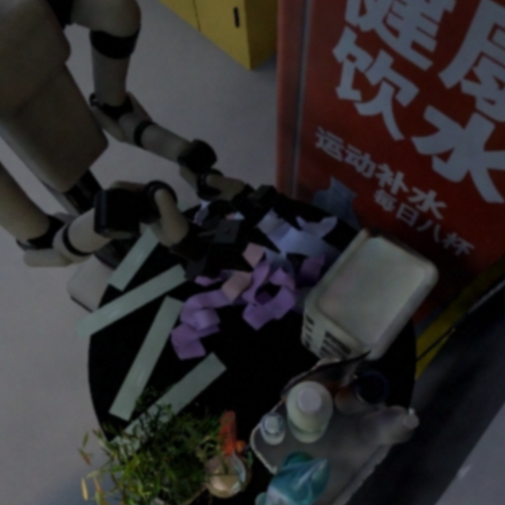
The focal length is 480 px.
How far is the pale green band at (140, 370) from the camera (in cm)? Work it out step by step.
Actual size ≈ 29.4 cm
Edges: (118, 416), (176, 299)
Size in pixels = √((176 - 118)² + (416 - 299)²) = 131 px
Distance from the camera = focal length × actual size / size in pixels = 480 × 29.4 / 131 = 107.7 cm
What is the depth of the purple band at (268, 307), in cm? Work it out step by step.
Actual size ≈ 14.9 cm
Edges: (245, 320), (301, 291)
Size in pixels = √((301 - 245)² + (320 - 291)²) = 63 px
Distance from the camera = focal length × actual size / size in pixels = 480 × 14.9 / 63 = 113.5 cm
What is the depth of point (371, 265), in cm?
89.9
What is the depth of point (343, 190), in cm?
119.1
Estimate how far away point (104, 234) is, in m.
0.679
